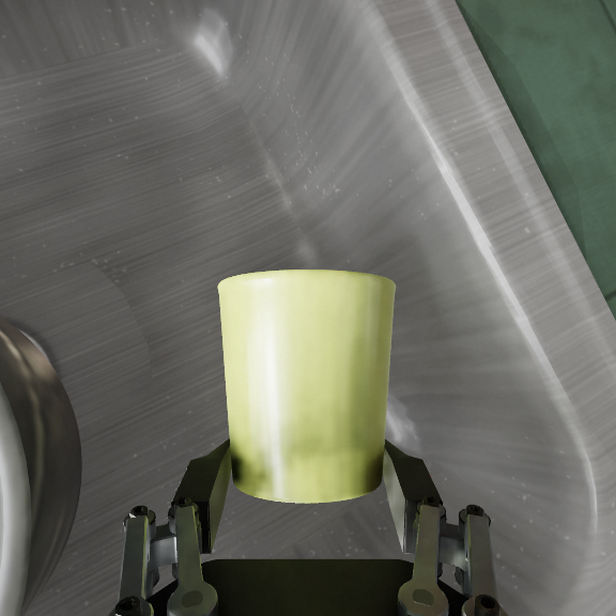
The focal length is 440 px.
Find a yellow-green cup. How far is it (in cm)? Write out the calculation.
Position in the image: (339, 321)
Edge pixels: (306, 269), (306, 502)
Size in the image = 502 - 269 = 233 px
Physical size ≈ 8.7 cm
Distance = focal length * physical size / size in the image = 440 * 8.7 / 233 = 16.4 cm
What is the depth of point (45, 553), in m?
0.188
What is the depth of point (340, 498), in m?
0.167
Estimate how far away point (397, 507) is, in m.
0.162
